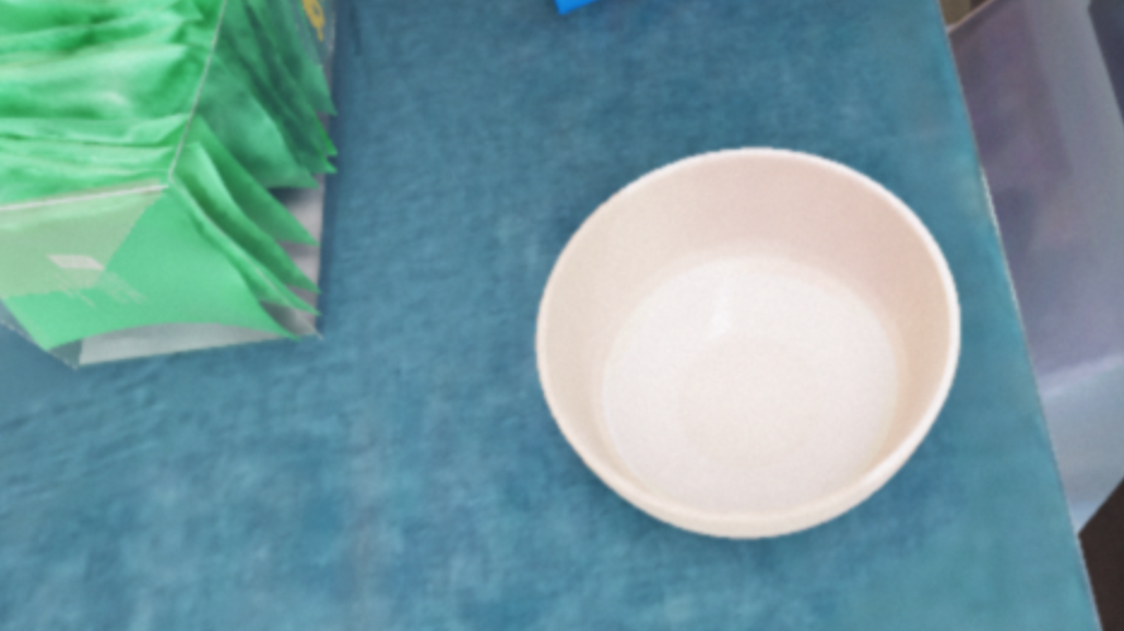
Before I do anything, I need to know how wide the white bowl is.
4.5 inches.

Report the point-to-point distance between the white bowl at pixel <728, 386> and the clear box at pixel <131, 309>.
7.7 inches.

